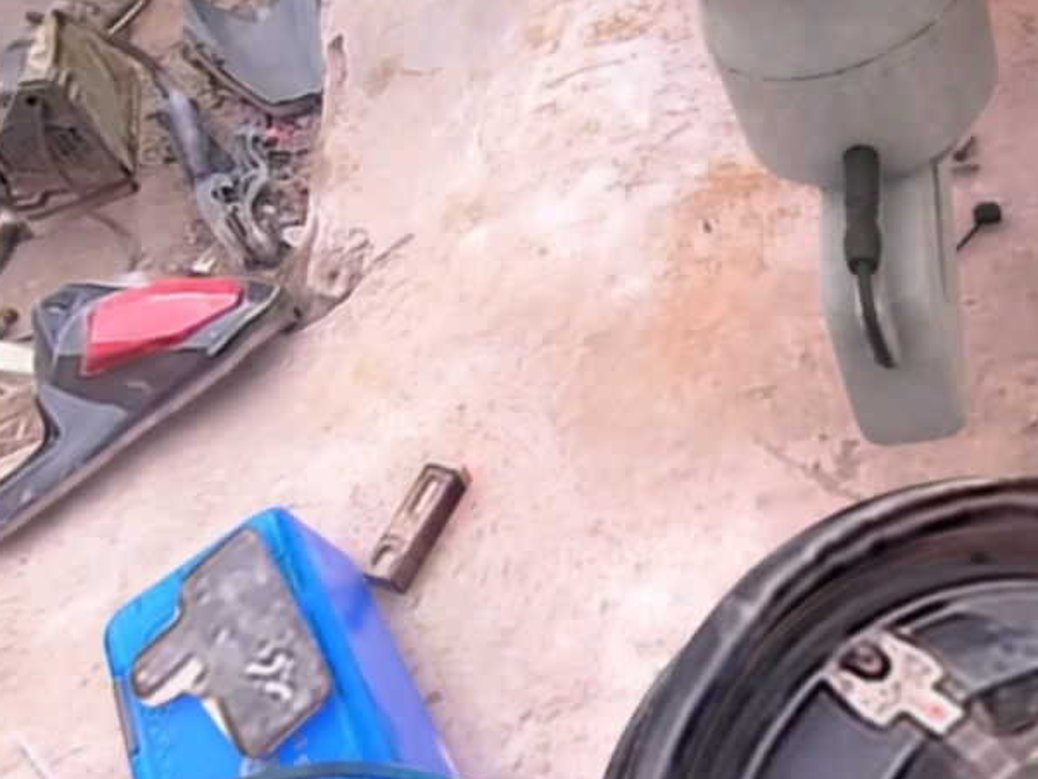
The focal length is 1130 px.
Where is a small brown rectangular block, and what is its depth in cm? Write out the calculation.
Position in the image: (443, 475)
Edge pixels: (379, 588), (454, 463)
Size in pixels = sqrt((454 - 379)**2 + (588 - 463)**2) = 146 px
Actual size ~ 7.5 cm
Distance from the camera = focal length * actual size / size in pixels = 1130 * 7.5 / 146 = 58.0 cm
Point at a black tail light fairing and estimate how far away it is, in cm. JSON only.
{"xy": [88, 403], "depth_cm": 74.3}
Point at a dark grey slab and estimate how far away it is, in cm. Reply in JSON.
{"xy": [235, 627], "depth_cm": 50.4}
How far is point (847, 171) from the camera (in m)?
0.351
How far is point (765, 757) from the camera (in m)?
0.280
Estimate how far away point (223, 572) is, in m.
0.526
